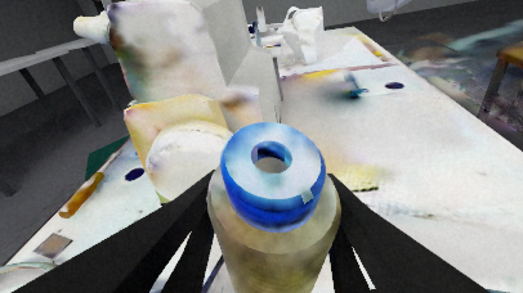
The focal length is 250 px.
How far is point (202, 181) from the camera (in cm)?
9.6
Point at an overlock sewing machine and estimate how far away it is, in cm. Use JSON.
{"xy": [169, 58], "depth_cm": 23.0}
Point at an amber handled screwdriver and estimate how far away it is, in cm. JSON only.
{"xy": [66, 210], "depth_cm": 29.0}
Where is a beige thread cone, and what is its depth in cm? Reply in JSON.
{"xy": [294, 217], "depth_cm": 7.0}
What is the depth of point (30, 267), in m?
0.236
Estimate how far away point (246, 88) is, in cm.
24.7
